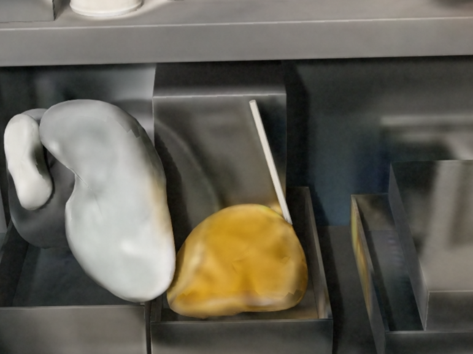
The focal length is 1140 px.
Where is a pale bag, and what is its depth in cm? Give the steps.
Location: (113, 193)
Endpoints: (87, 99), (141, 301)
Apparent size = sqrt((141 - 87)^2 + (301 - 99)^2) = 209 px
Physical size: about 18.0 cm
Depth = focal length * physical size / apparent size = 1140 * 18.0 / 209 = 98.2 cm
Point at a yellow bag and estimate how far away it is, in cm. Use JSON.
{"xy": [224, 267], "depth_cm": 99.7}
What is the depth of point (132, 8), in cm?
87.0
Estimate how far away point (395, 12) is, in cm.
85.2
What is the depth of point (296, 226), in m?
1.25
